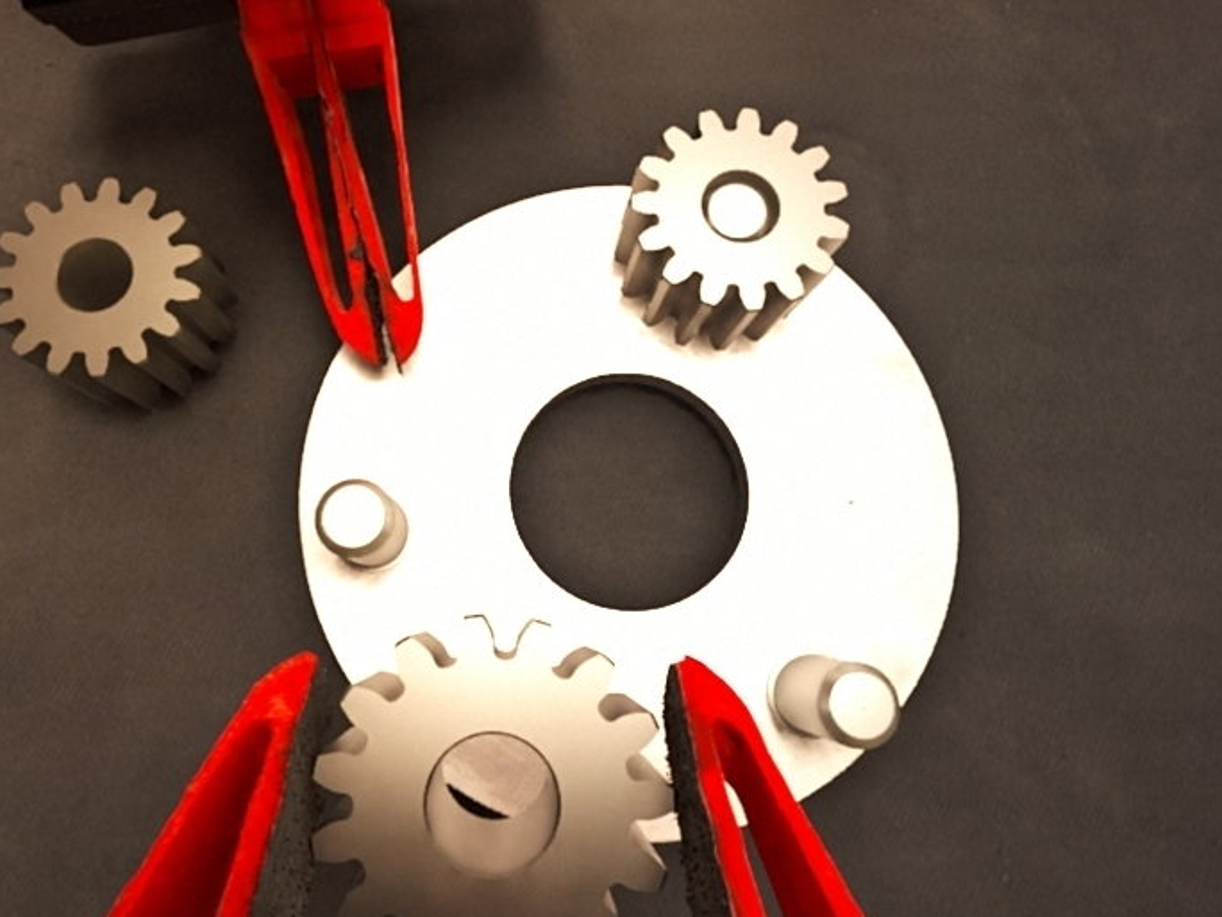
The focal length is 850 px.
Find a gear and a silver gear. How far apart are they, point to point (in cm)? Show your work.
Gear: pixel (95, 290), depth ≈ 18.4 cm
Silver gear: pixel (535, 855), depth ≈ 9.7 cm
Offset in the image plane ≈ 12.1 cm
Depth offset = 18.4 − 9.7 = 8.7 cm
Distance = √(offset in the image plane² + depth offset²) = √(12.1² + 8.7²) = 14.9 cm
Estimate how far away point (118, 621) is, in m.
0.180
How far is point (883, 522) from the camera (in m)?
0.177
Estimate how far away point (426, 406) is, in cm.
18.2
